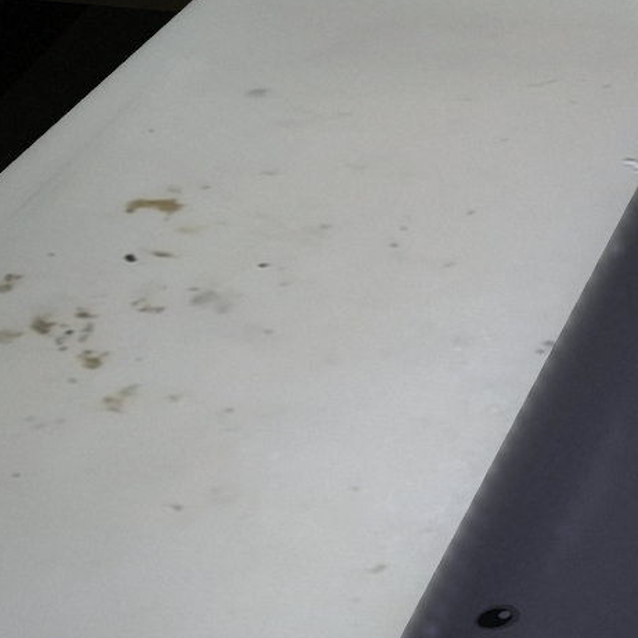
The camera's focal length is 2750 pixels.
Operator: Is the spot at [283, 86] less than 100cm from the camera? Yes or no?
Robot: Yes.
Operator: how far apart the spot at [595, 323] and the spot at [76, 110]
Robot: 17.9cm.
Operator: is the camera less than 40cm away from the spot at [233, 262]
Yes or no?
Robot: No.
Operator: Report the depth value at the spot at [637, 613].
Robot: 40.5cm.
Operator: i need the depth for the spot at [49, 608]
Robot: 45.3cm.
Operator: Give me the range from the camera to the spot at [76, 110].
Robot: 62.7cm.
